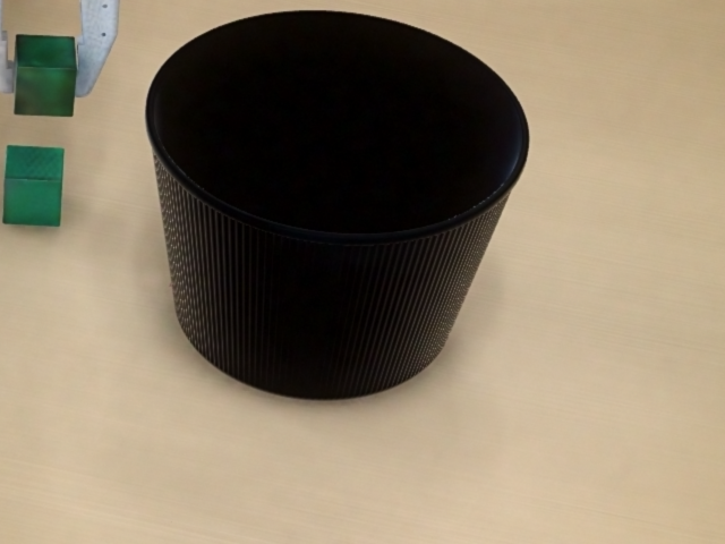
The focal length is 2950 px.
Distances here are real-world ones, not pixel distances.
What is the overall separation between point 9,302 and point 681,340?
0.232 meters

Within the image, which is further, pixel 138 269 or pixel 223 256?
pixel 138 269

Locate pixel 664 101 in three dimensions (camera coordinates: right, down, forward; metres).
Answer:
(0.117, -0.066, 1.139)

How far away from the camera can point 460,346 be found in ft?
3.310

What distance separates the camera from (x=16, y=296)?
3.299ft

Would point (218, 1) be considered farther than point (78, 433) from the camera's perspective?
Yes

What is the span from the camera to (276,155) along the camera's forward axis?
103.5 centimetres

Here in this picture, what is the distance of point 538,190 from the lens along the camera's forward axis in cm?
108.5

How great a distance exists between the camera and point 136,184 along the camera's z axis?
1063mm

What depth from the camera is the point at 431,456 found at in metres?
0.963

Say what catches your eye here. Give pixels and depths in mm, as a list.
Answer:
- black container (288,280): 931 mm
- green cube (53,57): 1004 mm

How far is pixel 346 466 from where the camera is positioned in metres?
0.954

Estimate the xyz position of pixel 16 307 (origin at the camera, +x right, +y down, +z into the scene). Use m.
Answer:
(-0.117, 0.012, 1.001)

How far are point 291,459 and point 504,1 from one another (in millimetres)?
296

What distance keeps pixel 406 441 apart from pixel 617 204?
0.162 metres

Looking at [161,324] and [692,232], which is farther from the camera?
[692,232]

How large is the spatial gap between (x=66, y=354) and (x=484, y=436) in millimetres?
142

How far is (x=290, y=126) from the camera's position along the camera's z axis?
3.380ft
